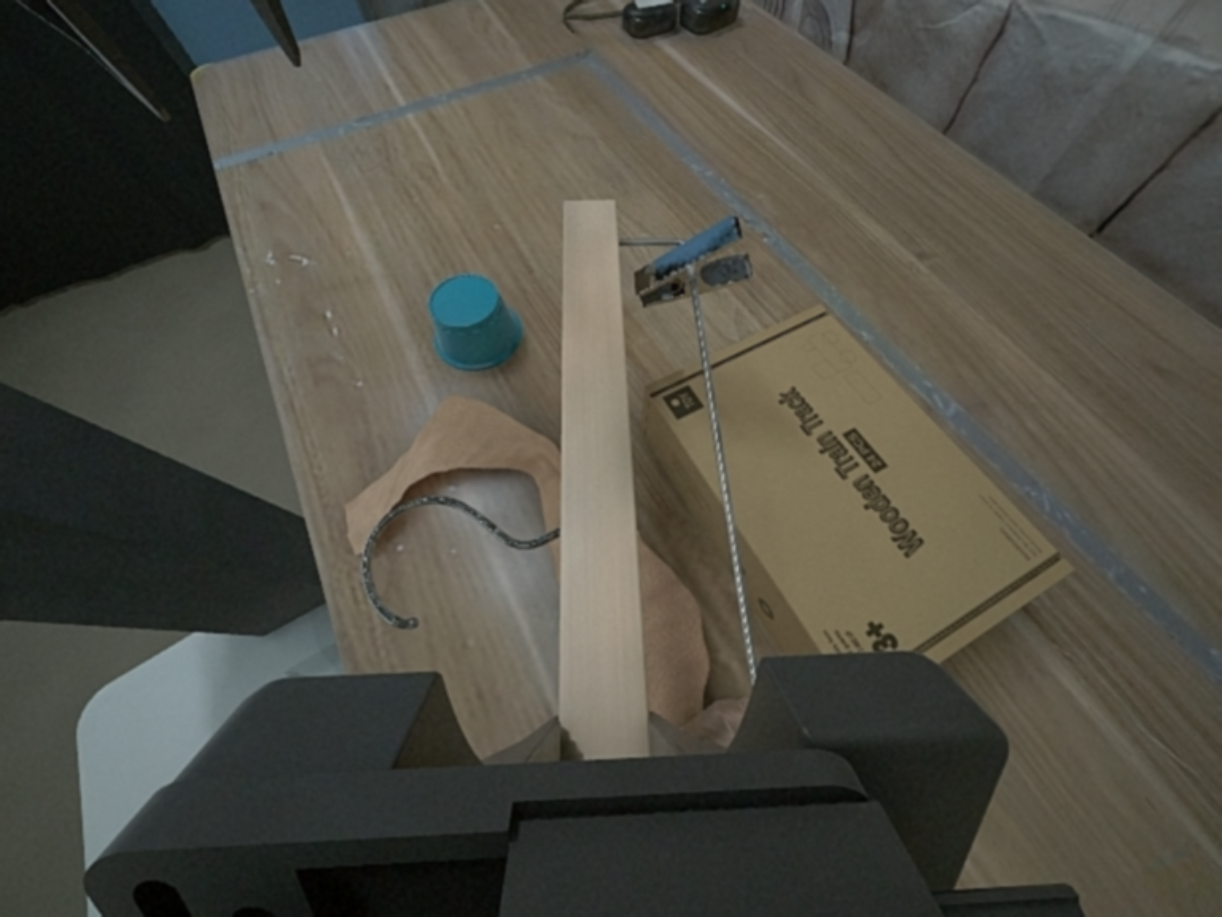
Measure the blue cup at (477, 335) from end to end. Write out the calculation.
True span ≈ 7.6 cm
Edges: (467, 274), (483, 369)
Apparent span = √((483 - 467)² + (369 - 274)²) = 96 px
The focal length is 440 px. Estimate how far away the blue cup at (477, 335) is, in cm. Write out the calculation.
Distance = focal length × true span / apparent span = 440 × 7.6 / 96 = 34.8 cm
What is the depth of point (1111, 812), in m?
0.243
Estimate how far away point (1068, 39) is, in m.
0.386
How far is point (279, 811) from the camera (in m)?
0.034
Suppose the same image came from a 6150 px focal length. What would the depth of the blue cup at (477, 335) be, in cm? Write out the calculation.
Distance = focal length × true span / apparent span = 6150 × 7.6 / 96 = 486.9 cm
